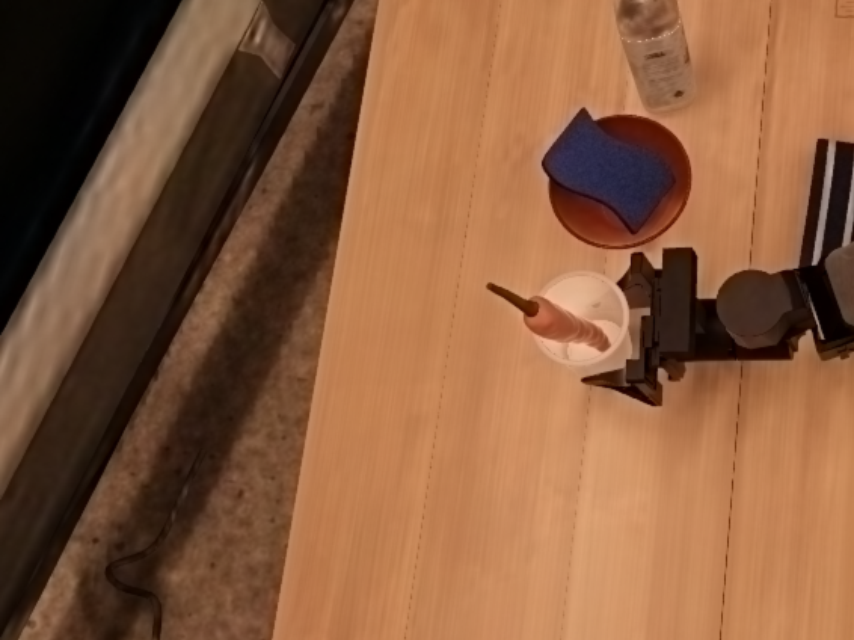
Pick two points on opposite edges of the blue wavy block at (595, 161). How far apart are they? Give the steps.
Physical span ≈ 12.0 cm
Edge pixels: (558, 137), (659, 203)
Apparent span = √((659 - 558)² + (203 - 137)²) = 121 px
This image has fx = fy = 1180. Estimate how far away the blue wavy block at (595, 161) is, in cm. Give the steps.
Depth = focal length × physical span / apparent span = 1180 × 12.0 / 121 = 117.0 cm
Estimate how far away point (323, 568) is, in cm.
118.6
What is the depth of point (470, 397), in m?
1.204
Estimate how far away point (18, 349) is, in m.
1.363
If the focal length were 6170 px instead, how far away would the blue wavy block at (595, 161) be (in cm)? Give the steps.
Depth = focal length × physical span / apparent span = 6170 × 12.0 / 121 = 611.9 cm
